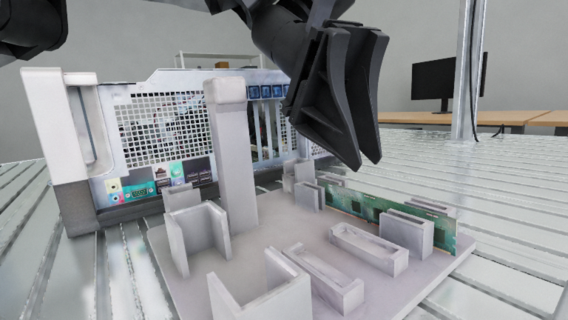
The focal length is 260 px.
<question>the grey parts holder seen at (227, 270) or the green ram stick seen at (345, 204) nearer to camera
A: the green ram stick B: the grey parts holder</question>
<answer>B</answer>
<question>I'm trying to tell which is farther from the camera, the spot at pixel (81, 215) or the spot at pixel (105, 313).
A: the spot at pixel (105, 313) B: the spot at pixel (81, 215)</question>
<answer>B</answer>
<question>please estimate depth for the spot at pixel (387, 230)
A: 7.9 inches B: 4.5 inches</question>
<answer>A</answer>
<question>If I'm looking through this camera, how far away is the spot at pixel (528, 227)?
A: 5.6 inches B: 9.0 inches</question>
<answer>B</answer>
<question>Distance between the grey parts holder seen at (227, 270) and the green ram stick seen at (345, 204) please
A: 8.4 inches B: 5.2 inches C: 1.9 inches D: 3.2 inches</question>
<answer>B</answer>
